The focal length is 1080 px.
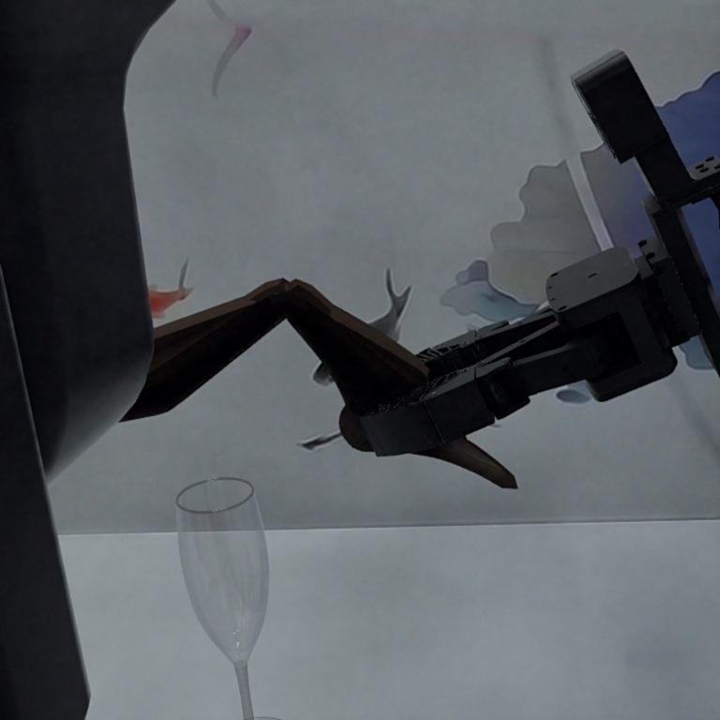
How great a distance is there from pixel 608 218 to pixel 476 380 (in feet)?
1.653

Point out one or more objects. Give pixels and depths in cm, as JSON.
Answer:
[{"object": "brown cloth", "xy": [232, 325], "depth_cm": 57.1}, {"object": "clear wine glass", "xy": [229, 522], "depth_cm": 72.3}]

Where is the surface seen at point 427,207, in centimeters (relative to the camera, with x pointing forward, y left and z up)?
(102.8, -6.5, 14.6)

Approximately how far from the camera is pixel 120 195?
1.028 feet

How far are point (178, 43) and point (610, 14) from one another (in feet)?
1.291

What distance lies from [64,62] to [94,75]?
0.023 m

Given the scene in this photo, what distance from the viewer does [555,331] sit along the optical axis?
565 mm

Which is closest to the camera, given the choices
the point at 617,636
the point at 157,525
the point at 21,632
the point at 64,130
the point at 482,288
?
the point at 21,632

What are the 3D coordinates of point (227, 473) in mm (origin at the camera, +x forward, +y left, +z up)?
(1142, 141, -121)

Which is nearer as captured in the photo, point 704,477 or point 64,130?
point 64,130

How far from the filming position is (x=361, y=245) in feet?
3.443

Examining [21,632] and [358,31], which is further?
[358,31]

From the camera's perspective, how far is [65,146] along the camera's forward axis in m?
0.277

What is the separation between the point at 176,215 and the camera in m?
1.064

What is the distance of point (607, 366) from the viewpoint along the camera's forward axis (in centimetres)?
54.3

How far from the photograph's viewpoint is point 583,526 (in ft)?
3.581

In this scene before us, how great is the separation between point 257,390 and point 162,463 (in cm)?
13.7

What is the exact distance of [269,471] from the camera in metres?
1.134
